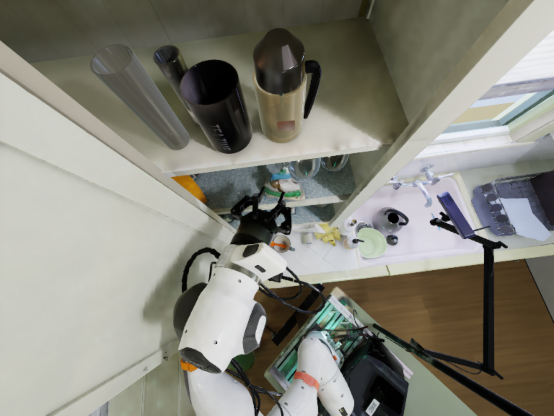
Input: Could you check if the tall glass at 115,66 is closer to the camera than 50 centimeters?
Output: yes
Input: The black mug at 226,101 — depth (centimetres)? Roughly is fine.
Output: 26 centimeters
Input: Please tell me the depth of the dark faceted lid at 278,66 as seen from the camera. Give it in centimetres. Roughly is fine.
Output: 23 centimeters
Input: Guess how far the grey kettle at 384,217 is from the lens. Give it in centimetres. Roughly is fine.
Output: 134 centimeters
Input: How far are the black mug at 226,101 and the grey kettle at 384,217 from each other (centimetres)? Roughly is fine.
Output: 133 centimeters
